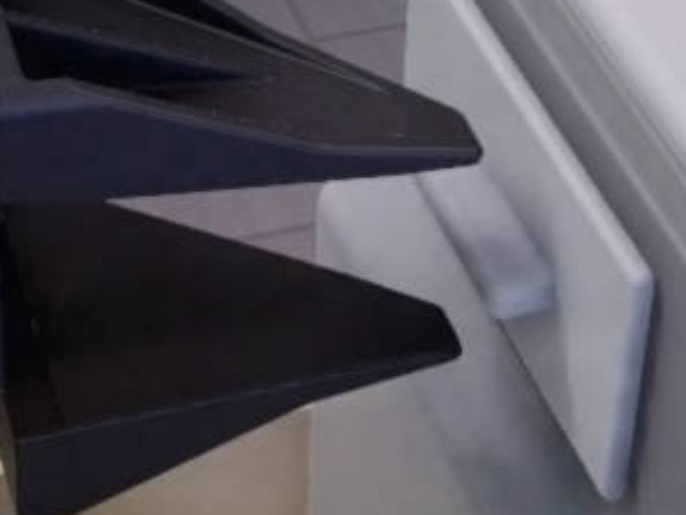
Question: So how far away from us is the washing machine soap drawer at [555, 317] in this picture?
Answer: About 416 mm

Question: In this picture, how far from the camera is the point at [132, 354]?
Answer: About 424 mm

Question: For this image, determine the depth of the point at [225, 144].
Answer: About 383 mm

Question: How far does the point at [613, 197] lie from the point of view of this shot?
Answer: About 392 mm

